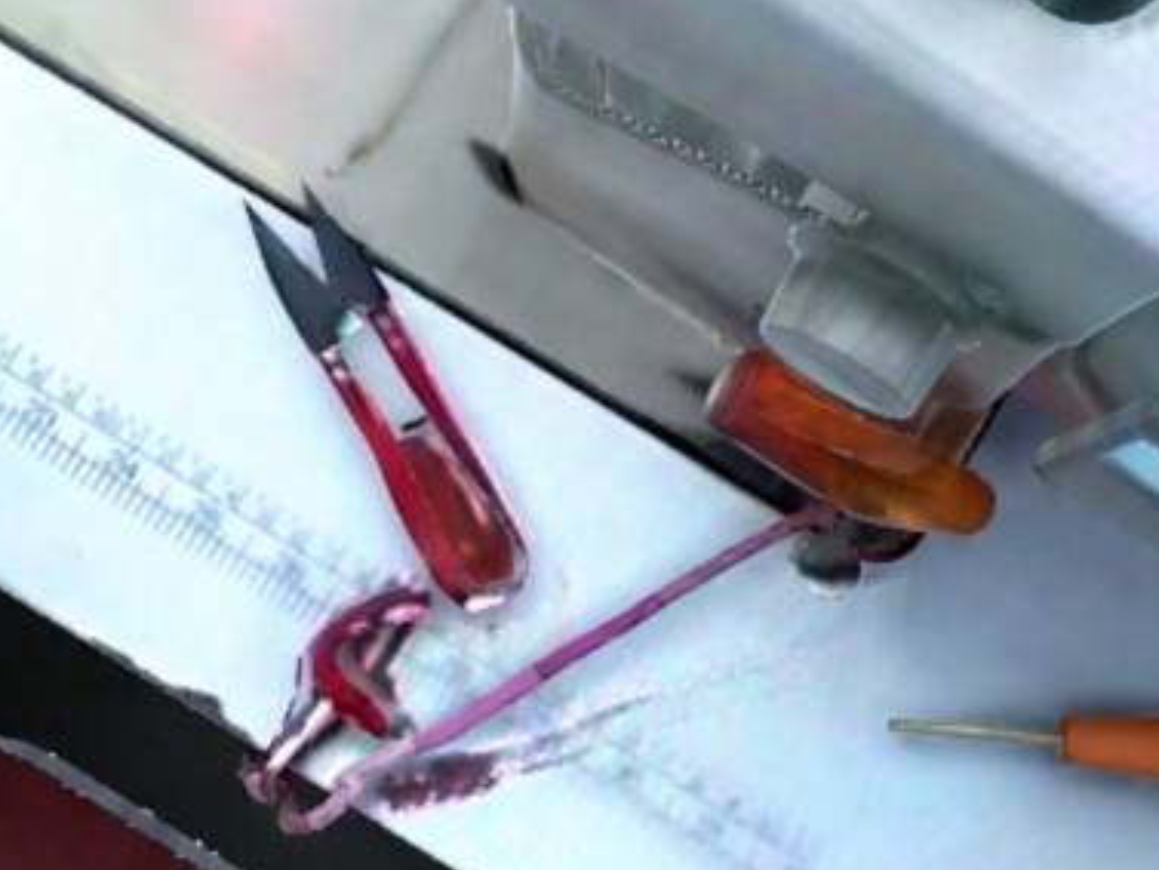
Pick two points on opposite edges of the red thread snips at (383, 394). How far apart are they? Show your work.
Actual span ≈ 2.3 cm
Edge pixels: (351, 412), (429, 369)
Span in pixels = sqrt((429 - 351)^2 + (412 - 369)^2) = 89 px
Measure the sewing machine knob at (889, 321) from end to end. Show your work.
Actual span ≈ 3.7 cm
Edge pixels: (787, 270), (952, 353)
Span in pixels = sqrt((952 - 787)^2 + (353 - 270)^2) = 185 px
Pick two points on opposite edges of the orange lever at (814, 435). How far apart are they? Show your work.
Actual span ≈ 6.6 cm
Edge pixels: (704, 411), (983, 474)
Span in pixels = sqrt((983 - 704)^2 + (474 - 411)^2) = 286 px
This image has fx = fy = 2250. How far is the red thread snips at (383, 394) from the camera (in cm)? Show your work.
Distance from the camera = focal length * actual span / span in pixels = 2250 * 2.3 / 89 = 58.1 cm
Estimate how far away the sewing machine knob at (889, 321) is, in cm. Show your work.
Distance from the camera = focal length * actual span / span in pixels = 2250 * 3.7 / 185 = 45.0 cm
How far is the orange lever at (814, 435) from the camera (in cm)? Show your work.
Distance from the camera = focal length * actual span / span in pixels = 2250 * 6.6 / 286 = 51.9 cm
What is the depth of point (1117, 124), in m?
0.374
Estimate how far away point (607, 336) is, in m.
0.589
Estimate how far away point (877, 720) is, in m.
0.580
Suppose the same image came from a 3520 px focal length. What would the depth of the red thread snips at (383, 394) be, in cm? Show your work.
Distance from the camera = focal length * actual span / span in pixels = 3520 * 2.3 / 89 = 91.0 cm
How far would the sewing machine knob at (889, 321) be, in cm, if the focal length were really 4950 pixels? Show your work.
Distance from the camera = focal length * actual span / span in pixels = 4950 * 3.7 / 185 = 99.0 cm
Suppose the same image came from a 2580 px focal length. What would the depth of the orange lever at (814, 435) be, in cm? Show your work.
Distance from the camera = focal length * actual span / span in pixels = 2580 * 6.6 / 286 = 59.5 cm
